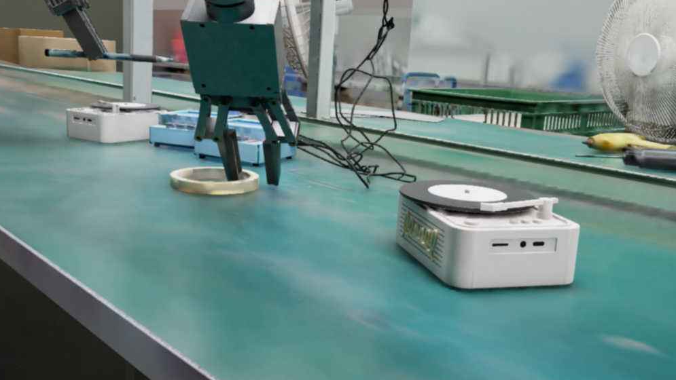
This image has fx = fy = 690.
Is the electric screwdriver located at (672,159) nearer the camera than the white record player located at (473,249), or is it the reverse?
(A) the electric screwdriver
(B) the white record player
B
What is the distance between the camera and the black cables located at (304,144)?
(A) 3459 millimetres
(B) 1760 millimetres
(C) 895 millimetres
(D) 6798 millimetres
C
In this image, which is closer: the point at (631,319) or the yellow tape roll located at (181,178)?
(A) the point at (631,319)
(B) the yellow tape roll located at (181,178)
A
